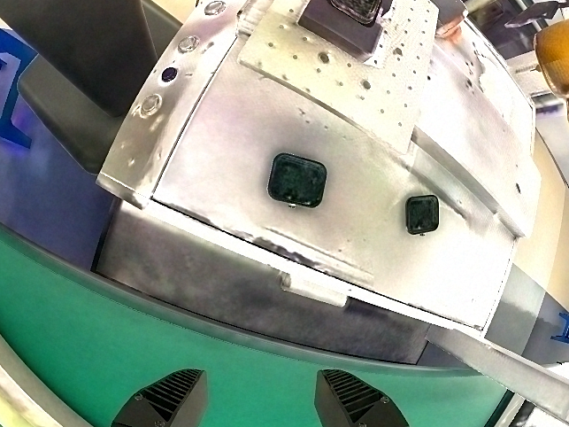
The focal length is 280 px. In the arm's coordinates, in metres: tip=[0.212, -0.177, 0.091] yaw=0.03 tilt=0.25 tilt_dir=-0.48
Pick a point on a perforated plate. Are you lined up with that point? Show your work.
Perforated plate: at (349, 72)
Going straight down, the gripper lands at: (247, 339)
Error right in the picture ≈ 0.077 m
Error up in the picture ≈ 0.200 m
Picture right, in the arm's axes = (cos(yaw), sin(yaw)) = (cos(0.03), sin(0.03)) = (1.000, 0.030)
Picture up, in the arm's axes = (-sin(yaw), cos(yaw)) = (-0.030, 1.000)
Move = error right * picture right + error up * picture up = 0.077 * (1.000, 0.030) + 0.200 * (-0.030, 1.000) = (0.071, 0.202) m
Goal = tip + move = (0.212, -0.177) + (0.071, 0.202) = (0.283, 0.025) m
Length of the move = sqrt(0.071^2 + 0.202^2) = 0.214 m
Lined up (within 0.02 m)? 0.214 >= 0.02, so no
